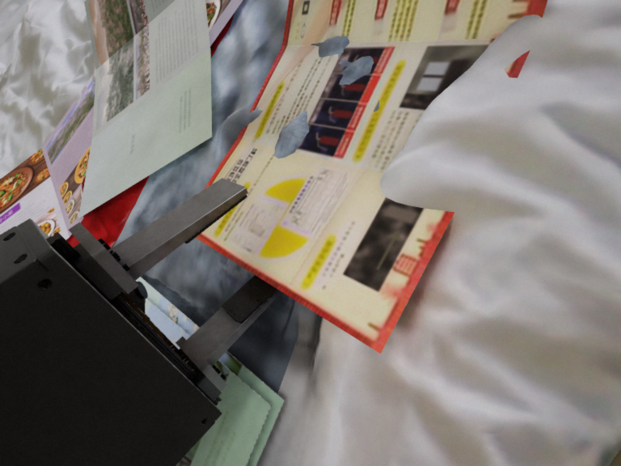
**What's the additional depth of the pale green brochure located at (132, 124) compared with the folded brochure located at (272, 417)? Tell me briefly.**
7.7 inches more distance.

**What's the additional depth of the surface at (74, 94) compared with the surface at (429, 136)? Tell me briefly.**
14.0 inches more distance.

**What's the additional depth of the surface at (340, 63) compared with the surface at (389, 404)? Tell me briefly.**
3.4 inches more distance.

